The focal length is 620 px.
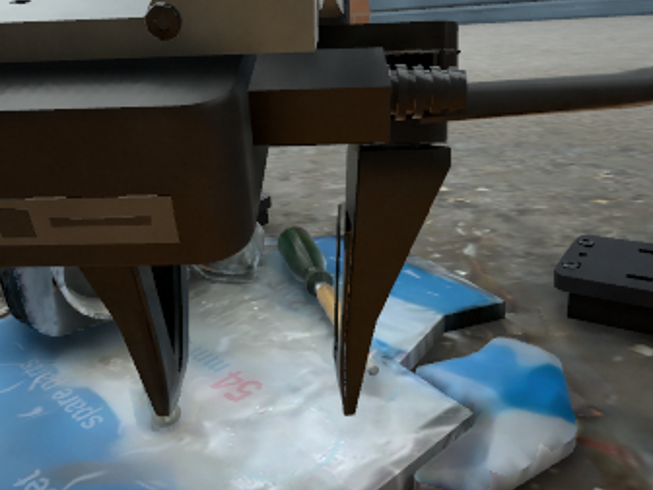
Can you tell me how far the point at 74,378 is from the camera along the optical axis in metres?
0.34

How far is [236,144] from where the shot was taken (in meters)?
0.08

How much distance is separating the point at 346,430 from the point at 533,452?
7.9 cm

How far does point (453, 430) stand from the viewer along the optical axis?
277 millimetres

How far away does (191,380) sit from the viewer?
32.6 centimetres

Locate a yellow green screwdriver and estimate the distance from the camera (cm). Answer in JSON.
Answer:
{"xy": [296, 257], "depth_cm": 41.8}

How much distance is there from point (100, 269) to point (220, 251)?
80mm

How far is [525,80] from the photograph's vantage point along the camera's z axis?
9.0 centimetres

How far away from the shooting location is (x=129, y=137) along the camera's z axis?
71 millimetres

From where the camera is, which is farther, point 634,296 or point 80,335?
point 80,335

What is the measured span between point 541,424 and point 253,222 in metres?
0.23

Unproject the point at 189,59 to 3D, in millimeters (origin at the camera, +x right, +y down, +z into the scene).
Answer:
(-18, -25, 83)

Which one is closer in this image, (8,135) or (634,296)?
(8,135)

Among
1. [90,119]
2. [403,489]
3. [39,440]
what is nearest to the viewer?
[90,119]

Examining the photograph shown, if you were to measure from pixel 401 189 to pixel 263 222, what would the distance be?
1.438 feet

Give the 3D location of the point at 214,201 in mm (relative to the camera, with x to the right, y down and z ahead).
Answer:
(-14, -5, 77)

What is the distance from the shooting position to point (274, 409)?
29.8 centimetres

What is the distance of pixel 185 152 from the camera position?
7.2cm
